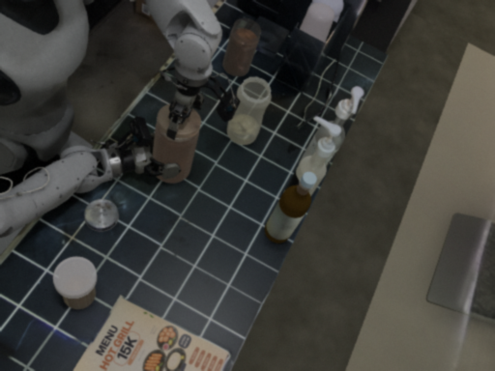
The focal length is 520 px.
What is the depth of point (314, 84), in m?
1.69
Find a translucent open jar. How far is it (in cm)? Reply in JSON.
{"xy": [248, 129], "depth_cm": 144.6}
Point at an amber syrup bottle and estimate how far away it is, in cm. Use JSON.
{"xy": [296, 200], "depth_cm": 120.6}
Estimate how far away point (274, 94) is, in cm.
163.8
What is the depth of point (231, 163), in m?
1.48
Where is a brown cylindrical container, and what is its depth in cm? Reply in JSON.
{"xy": [237, 42], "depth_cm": 151.6}
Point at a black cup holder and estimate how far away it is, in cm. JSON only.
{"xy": [303, 52], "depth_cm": 153.3}
